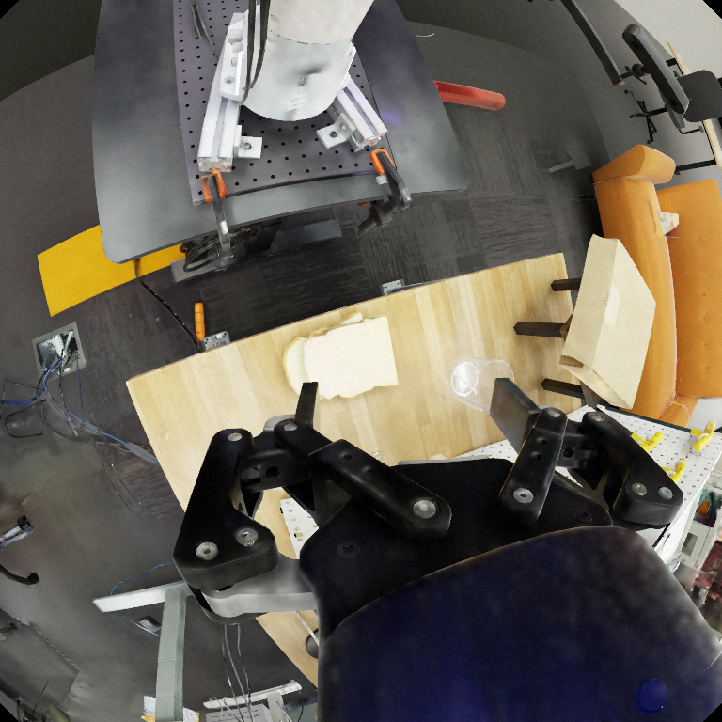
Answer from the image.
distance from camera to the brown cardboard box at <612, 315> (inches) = 18
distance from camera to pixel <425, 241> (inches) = 54
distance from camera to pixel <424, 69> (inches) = 19
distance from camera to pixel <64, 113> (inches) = 30
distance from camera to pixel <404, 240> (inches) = 53
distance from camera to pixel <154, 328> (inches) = 41
